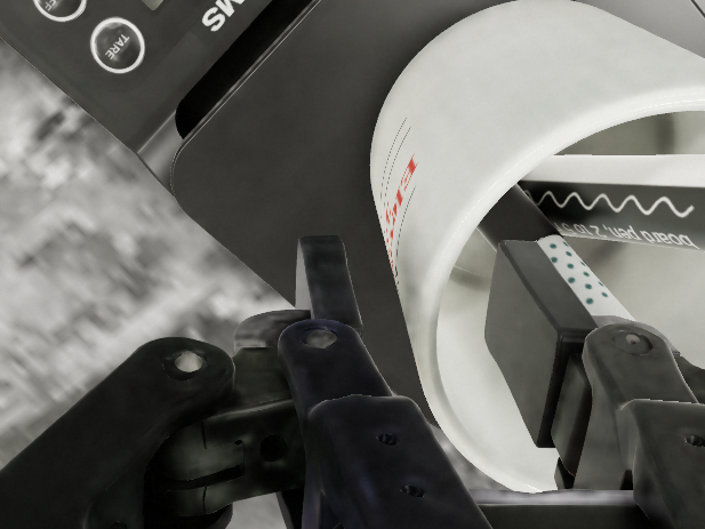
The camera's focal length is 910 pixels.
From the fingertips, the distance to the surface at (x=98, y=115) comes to 11.7 cm.
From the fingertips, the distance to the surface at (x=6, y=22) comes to 13.6 cm.
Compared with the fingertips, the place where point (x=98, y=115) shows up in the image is higher.
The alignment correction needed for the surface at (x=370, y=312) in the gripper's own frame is 0.4 cm right and 4.7 cm down.
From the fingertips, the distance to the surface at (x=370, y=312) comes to 8.9 cm.
